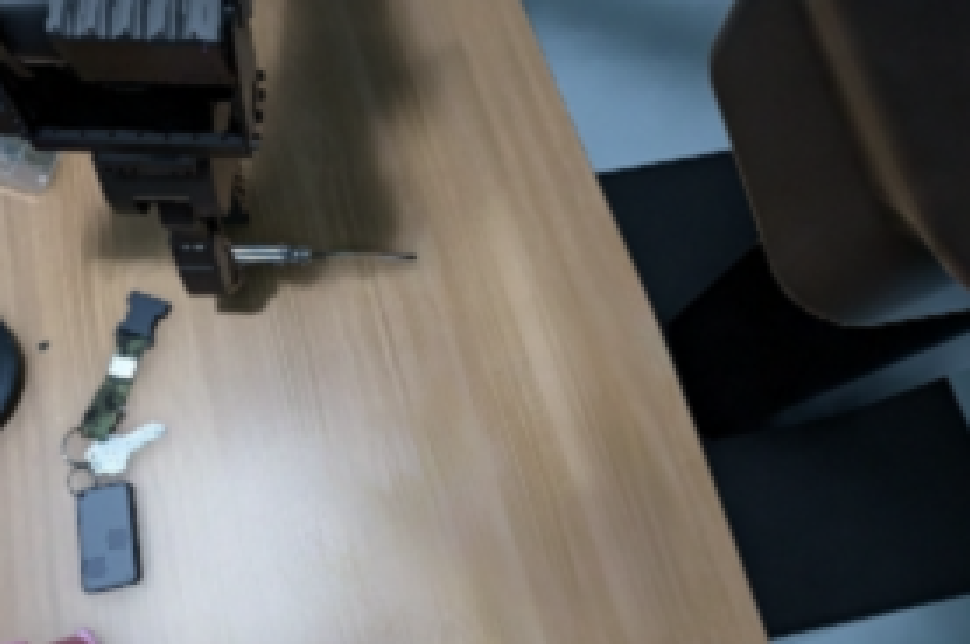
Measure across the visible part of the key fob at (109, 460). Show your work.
Actual span ≈ 18.0 cm
Endpoints: (85, 590), (140, 294)
Apparent span = √((140 - 85)² + (590 - 294)²) = 301 px
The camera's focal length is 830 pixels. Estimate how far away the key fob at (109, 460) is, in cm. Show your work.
Distance = focal length · actual span / apparent span = 830 · 18.0 / 301 = 49.6 cm
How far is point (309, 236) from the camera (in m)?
0.57
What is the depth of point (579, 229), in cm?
58.0
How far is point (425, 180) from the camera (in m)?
0.59
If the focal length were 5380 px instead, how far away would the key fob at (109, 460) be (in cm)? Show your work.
Distance = focal length · actual span / apparent span = 5380 · 18.0 / 301 = 321.7 cm
